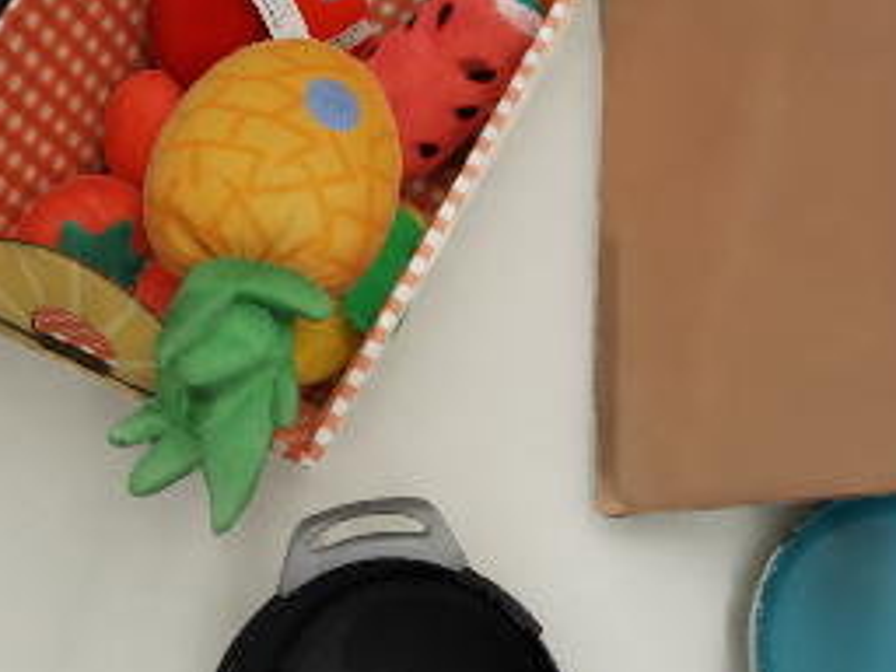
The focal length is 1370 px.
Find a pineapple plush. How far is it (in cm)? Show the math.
Pixel: (229, 180)
Edge pixels: (149, 496), (331, 38)
Apparent size = √((331 − 149)² + (496 − 38)²) = 493 px
Real size ≈ 16.4 cm
Distance from the camera = focal length × real size ÷ apparent size = 1370 × 16.4 ÷ 493 = 45.6 cm
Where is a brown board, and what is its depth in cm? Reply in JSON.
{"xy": [820, 124], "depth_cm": 49.4}
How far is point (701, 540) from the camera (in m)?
0.512
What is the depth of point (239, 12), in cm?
50.8
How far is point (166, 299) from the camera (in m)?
0.494
